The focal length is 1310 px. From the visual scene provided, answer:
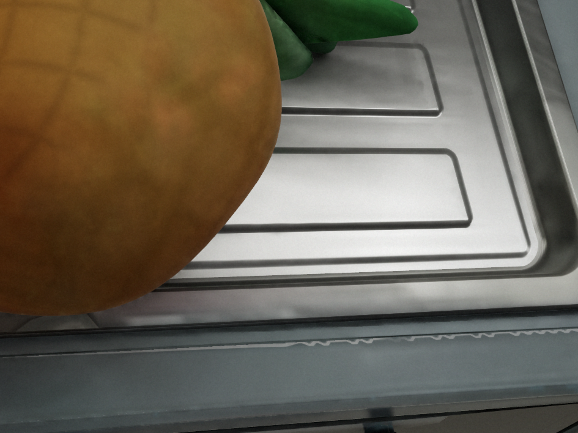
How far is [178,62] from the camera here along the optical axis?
0.256 m

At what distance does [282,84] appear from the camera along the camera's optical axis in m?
0.363

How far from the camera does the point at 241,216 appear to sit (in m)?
0.339

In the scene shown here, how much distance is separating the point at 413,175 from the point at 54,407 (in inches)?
5.00

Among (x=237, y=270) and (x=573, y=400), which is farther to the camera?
(x=573, y=400)

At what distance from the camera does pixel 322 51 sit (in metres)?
0.369

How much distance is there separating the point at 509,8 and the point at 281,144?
0.299ft

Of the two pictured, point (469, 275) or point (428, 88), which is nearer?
point (469, 275)

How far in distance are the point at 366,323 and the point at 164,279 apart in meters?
0.071

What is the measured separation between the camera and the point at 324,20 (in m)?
0.335

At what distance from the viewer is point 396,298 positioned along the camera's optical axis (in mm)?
333

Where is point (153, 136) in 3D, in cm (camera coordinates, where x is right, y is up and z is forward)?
(-2.6, 1.5, 25.2)

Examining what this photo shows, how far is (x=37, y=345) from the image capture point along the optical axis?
0.295m

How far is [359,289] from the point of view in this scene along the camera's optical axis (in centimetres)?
33.0

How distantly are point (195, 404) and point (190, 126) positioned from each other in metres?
0.075

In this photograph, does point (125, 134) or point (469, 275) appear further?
point (469, 275)

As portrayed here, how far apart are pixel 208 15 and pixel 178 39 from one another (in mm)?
10

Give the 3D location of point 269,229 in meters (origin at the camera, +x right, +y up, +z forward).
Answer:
(-0.005, -0.003, 0.341)

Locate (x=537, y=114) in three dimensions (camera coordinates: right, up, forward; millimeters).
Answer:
(72, 30, 383)

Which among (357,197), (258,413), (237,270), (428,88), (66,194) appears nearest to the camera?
(66,194)

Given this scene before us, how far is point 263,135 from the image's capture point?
28.2 centimetres

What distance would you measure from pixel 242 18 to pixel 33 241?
64mm

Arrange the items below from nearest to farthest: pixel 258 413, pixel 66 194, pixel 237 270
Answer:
pixel 66 194 < pixel 258 413 < pixel 237 270
